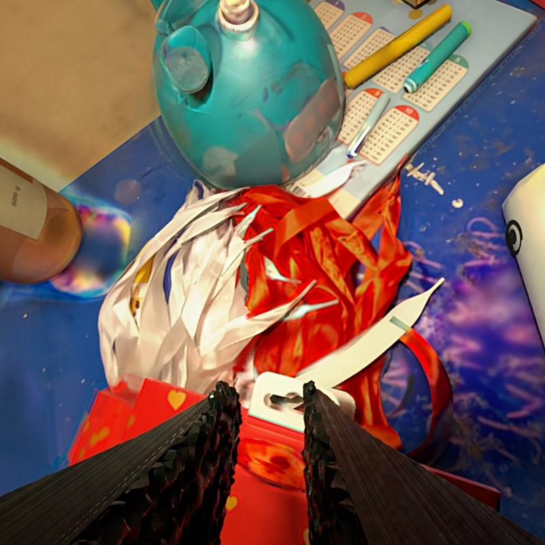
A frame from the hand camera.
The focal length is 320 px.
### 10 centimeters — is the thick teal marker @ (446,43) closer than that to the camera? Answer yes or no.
no

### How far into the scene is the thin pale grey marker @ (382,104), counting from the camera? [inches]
Depth: 10 inches.

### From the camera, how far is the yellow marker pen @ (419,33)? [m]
Close to 0.26 meters.

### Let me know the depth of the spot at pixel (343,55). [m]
0.29 meters.

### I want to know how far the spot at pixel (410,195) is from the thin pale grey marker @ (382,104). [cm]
Roughly 8 centimeters in a straight line.

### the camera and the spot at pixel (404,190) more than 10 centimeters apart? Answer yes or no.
yes

